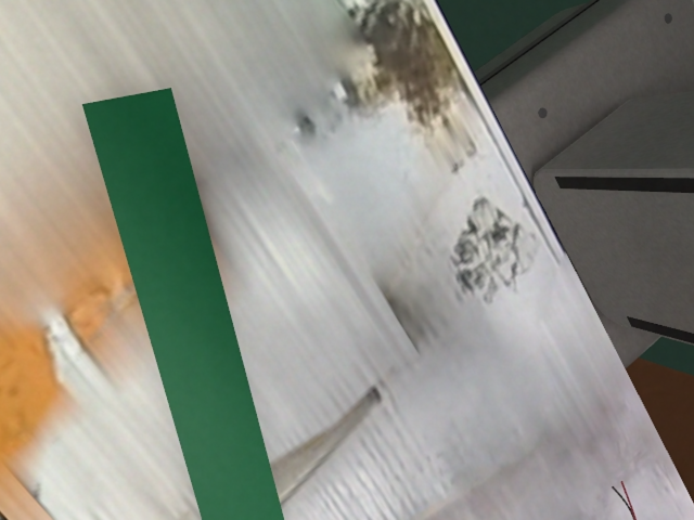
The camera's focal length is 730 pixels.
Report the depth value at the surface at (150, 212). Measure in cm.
26.3 centimeters
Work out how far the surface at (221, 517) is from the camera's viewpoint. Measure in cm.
28.6 centimeters
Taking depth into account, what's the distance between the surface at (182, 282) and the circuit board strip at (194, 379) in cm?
3.7 centimeters
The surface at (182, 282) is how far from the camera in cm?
27.0 centimeters
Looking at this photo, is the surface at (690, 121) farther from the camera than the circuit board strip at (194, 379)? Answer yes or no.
yes
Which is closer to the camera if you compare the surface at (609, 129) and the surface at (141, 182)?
the surface at (141, 182)
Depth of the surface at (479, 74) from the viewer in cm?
98.8 centimeters
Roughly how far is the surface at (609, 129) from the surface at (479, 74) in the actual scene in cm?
24.6 centimeters
